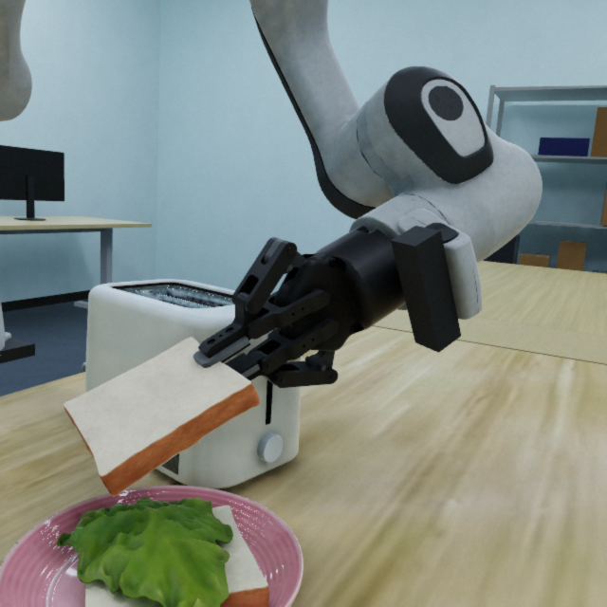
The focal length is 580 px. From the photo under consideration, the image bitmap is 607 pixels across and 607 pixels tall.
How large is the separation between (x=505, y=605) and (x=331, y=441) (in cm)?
27.7

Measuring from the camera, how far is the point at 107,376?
0.58 metres

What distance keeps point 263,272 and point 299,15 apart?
28.6cm

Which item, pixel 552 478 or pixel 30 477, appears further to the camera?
pixel 552 478

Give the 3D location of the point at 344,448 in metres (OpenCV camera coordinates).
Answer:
(0.045, 0.156, 0.633)

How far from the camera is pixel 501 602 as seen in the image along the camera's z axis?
400mm

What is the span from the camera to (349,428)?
689 mm

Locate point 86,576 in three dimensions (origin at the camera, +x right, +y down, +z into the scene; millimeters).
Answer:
(-132, 166, 355)

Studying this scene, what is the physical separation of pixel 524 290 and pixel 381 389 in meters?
1.33

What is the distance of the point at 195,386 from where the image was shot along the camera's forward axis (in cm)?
39.3

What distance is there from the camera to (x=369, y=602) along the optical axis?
1.284ft

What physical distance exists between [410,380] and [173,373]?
542 mm

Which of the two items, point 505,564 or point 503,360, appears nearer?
point 505,564

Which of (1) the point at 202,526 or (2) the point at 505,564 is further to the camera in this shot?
(2) the point at 505,564

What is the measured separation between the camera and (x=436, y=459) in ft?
2.03

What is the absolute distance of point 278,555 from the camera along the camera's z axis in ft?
1.35

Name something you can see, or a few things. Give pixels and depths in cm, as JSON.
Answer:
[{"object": "green lettuce", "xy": [149, 550], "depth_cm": 36.5}]

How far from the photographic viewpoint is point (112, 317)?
1.874 feet
